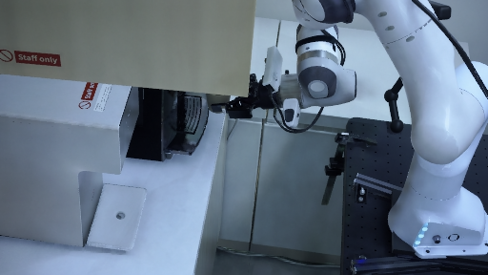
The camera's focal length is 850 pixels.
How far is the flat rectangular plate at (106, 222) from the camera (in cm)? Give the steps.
Real size ≈ 9.7 cm
Edge pixels: (98, 211), (139, 221)
Apparent size = sqrt((139 - 98)^2 + (221 - 211)^2) = 42 px
Distance = focal length * real size / apparent size = 850 * 9.7 / 42 = 196.3 cm
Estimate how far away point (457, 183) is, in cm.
169.5
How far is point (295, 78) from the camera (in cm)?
203.1
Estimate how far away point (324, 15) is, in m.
1.567
